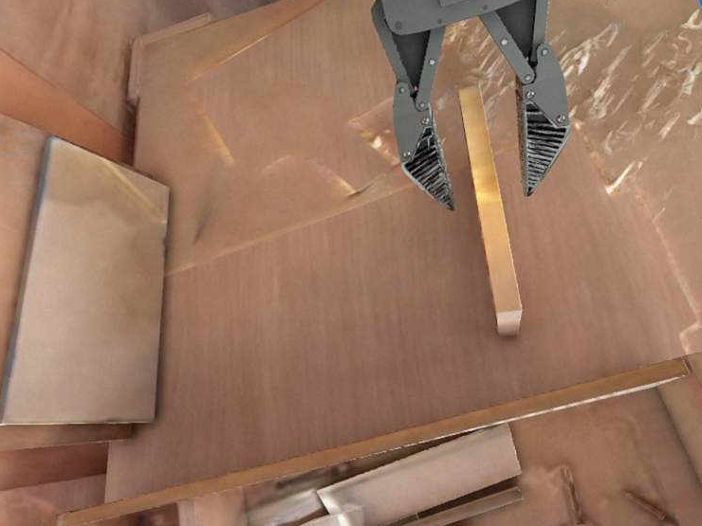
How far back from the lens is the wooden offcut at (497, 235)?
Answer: 30.5 centimetres from the camera.
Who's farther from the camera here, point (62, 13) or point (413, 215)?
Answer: Farther: point (62, 13)
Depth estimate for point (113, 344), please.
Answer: It's 45.0 centimetres away.
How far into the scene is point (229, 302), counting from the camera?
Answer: I'd estimate 48.1 centimetres.
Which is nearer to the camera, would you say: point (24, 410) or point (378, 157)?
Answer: The nearer one is point (24, 410).
